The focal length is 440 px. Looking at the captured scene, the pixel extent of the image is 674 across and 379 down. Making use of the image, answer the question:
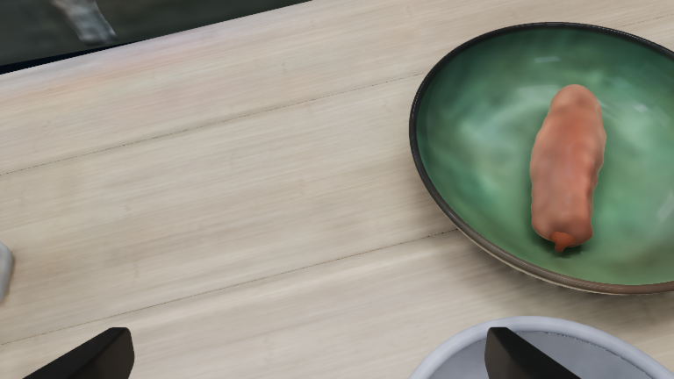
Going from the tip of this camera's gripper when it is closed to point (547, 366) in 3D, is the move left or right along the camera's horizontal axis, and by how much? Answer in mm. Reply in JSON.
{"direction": "right", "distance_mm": 48}

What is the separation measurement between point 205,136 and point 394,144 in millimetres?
159

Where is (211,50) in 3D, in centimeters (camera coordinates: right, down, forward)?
(-12.4, -13.8, 43.7)

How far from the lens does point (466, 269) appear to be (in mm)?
283

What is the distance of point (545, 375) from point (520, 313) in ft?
0.649

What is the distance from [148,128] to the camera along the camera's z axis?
1.269 feet

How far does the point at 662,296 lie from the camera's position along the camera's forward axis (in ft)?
0.856

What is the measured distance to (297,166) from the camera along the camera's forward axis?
34.5 centimetres

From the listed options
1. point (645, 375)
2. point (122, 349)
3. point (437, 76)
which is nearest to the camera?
point (122, 349)

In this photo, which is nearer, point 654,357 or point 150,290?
point 654,357

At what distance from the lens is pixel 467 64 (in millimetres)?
334

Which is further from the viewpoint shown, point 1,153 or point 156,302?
point 1,153

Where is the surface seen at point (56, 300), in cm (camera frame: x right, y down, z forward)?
(-19.4, 7.7, 30.5)

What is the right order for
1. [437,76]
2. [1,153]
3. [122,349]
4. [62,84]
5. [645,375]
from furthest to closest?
[62,84], [1,153], [437,76], [645,375], [122,349]

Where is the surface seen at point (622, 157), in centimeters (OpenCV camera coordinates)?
(19.8, -2.2, 30.5)

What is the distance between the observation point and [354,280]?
0.945 ft

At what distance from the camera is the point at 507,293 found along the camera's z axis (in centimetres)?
27.2

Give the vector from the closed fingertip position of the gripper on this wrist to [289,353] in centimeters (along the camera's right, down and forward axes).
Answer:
(-2.2, 6.2, 15.9)

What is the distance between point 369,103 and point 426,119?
0.248 ft

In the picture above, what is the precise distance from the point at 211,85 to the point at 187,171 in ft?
0.322

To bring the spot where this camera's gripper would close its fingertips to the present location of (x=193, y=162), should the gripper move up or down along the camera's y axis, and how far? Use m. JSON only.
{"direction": "up", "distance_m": 0.060}

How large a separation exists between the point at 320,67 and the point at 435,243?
0.659 ft

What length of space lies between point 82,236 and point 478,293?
28.8 centimetres

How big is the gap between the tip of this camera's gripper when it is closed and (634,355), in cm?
10.5

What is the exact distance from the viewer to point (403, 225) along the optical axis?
1.003 feet

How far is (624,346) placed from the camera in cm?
13.9

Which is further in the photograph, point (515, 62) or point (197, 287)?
point (515, 62)
